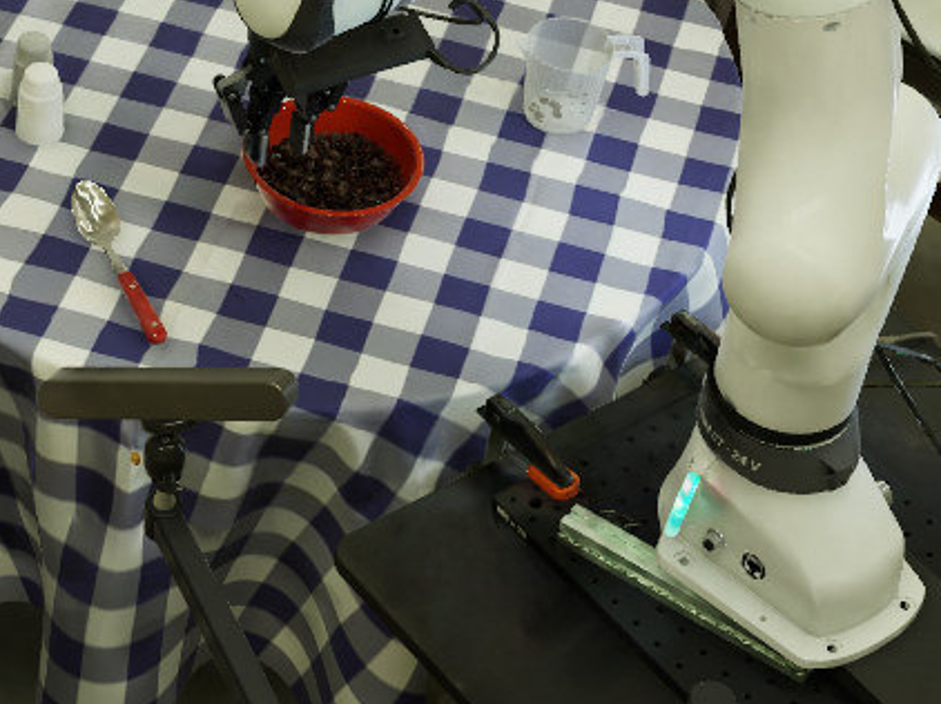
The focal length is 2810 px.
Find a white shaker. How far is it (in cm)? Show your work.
Location: (45, 85)
Endpoints: (39, 62), (39, 144)
Size in the image = 144 - 62 = 82 px
True size ≈ 7.8 cm
Distance from the camera = focal length · true size / size in the image = 2810 · 7.8 / 82 = 267.3 cm
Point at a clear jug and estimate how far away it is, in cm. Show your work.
Location: (580, 65)
Endpoints: (577, 17), (590, 118)
Size in the image = √((590 - 577)² + (118 - 17)²) = 102 px
True size ≈ 9.7 cm
Distance from the camera = focal length · true size / size in the image = 2810 · 9.7 / 102 = 267.2 cm
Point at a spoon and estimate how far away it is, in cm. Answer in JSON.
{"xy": [103, 230], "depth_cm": 249.2}
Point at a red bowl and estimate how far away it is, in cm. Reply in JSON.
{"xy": [366, 123], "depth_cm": 257.8}
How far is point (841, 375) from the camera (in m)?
2.066
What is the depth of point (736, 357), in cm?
208.7
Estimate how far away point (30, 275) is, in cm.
244.4
